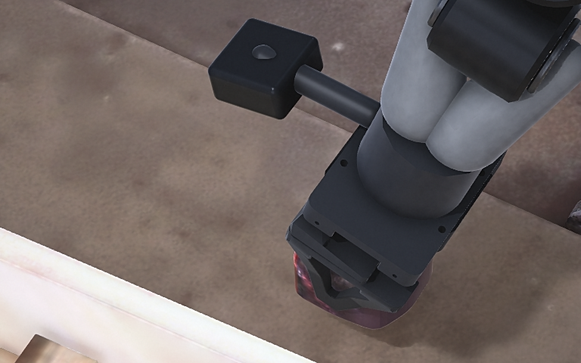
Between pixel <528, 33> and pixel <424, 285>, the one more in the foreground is pixel <528, 33>.
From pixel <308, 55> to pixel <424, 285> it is 15.7 centimetres.
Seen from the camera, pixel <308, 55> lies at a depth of 105.7 centimetres.
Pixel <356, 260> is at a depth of 105.5 centimetres.
